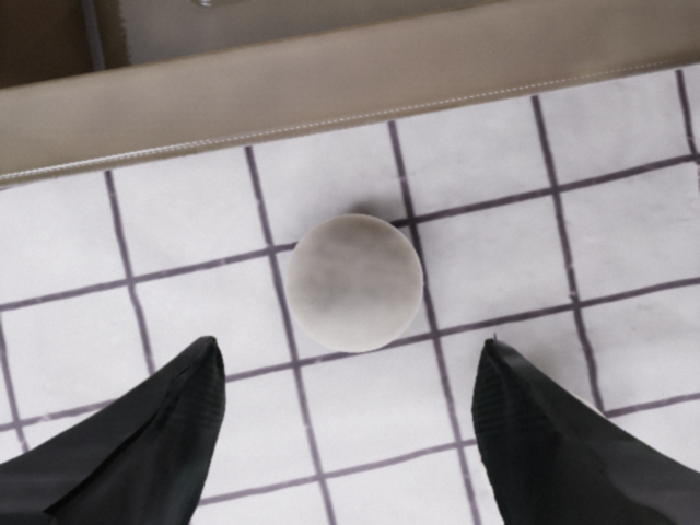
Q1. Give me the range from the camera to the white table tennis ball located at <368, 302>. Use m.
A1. roughly 0.131 meters

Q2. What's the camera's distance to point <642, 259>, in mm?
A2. roughly 171 millimeters

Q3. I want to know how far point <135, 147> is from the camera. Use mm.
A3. roughly 81 millimeters

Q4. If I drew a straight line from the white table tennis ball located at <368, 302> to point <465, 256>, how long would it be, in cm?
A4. roughly 5.3 centimeters

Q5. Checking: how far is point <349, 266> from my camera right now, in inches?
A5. roughly 5.2 inches

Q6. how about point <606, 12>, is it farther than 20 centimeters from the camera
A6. no

